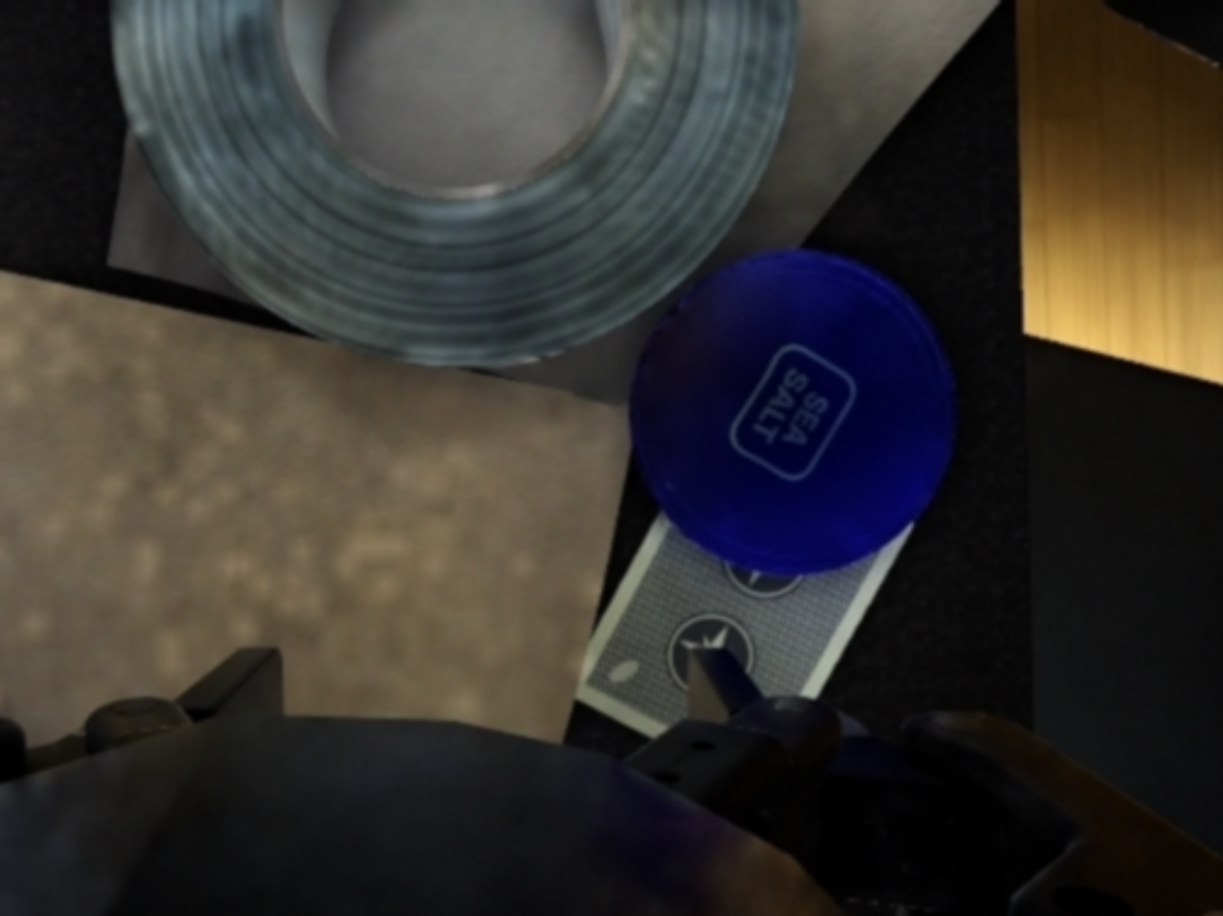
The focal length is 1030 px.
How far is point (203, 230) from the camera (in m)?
0.232
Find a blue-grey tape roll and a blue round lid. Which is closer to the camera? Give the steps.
Blue-grey tape roll: at (286, 171), depth: about 23.1 cm
Blue round lid: at (844, 378), depth: about 27.4 cm
Depths: 23.1 < 27.4
Closer to the camera: blue-grey tape roll
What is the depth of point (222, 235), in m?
0.232
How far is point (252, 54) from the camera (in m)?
0.229
